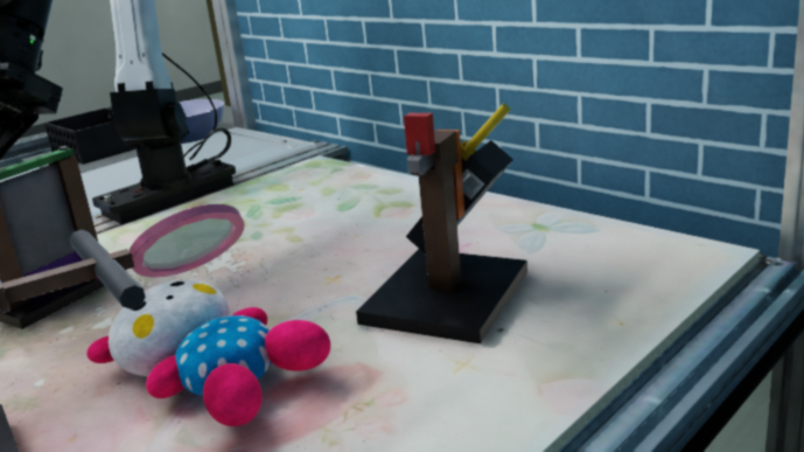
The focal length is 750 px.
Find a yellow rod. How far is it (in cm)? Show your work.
Pixel: (477, 137)
Endpoints: (467, 150), (507, 105)
Span in pixels = sqrt((507 - 467)**2 + (150 - 105)**2) = 60 px
Physical span ~ 5.8 cm
Depth = focal length * physical span / span in pixels = 750 * 5.8 / 60 = 72.5 cm
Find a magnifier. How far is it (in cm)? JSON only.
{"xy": [159, 250], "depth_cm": 57.6}
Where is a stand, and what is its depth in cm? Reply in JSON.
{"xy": [432, 287], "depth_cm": 70.6}
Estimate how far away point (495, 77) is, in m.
0.990
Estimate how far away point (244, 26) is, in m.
1.374
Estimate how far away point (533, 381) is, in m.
0.578
